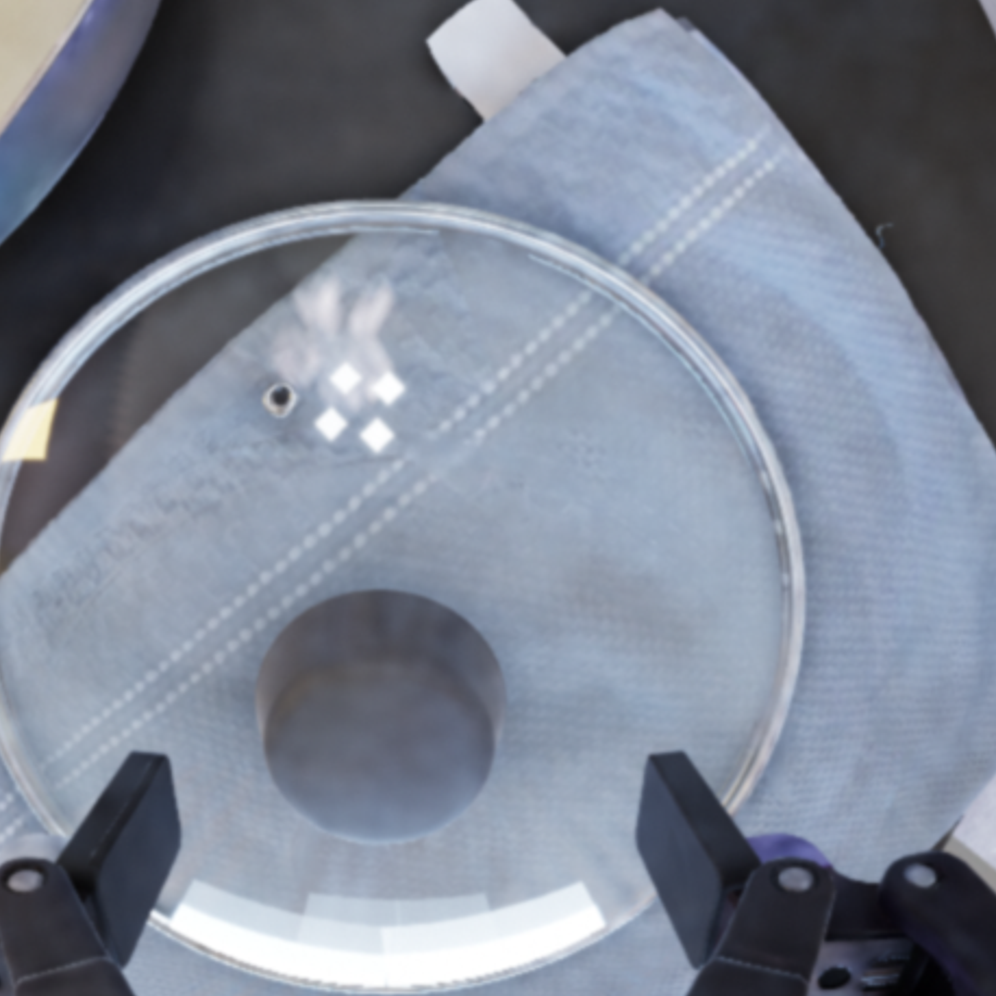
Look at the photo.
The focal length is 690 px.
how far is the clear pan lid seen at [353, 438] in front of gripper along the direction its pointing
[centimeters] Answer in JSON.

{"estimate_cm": 5.1}

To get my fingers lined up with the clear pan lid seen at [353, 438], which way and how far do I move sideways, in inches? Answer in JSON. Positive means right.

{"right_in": -0.5}

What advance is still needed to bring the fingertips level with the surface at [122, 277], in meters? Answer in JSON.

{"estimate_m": 0.077}

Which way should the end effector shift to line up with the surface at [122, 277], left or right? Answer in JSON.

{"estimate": "left"}

